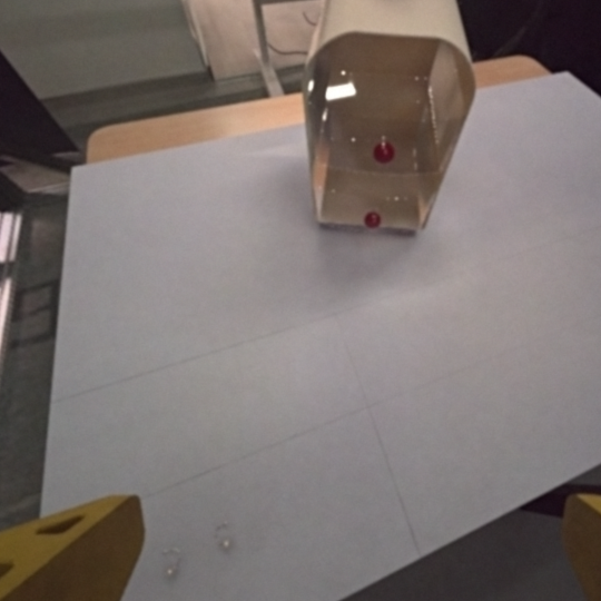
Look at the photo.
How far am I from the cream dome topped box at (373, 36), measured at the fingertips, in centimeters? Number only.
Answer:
38.7
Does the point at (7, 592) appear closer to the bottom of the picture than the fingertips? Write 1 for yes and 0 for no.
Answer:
1
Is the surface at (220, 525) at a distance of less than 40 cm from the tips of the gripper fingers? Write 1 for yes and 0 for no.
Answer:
1
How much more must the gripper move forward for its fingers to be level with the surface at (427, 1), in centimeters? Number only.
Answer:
19.9
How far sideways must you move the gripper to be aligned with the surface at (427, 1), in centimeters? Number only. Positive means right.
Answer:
5.4
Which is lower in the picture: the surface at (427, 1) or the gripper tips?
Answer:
the gripper tips
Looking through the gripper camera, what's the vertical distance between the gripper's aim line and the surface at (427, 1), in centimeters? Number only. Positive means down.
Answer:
-19.5
